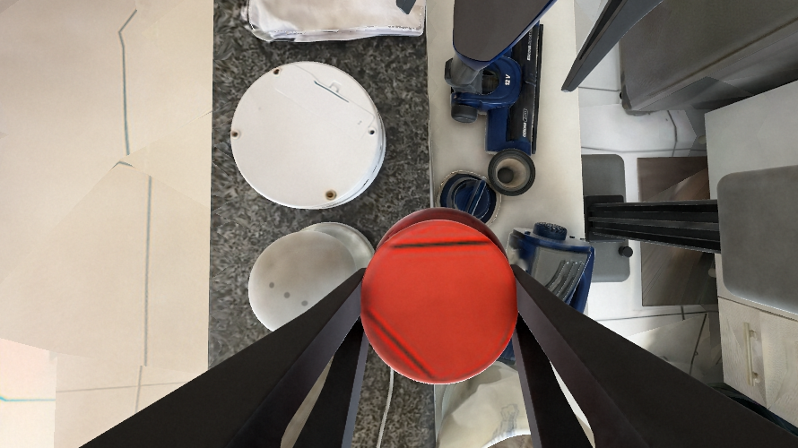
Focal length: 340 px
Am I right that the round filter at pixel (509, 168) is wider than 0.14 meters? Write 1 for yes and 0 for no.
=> 0
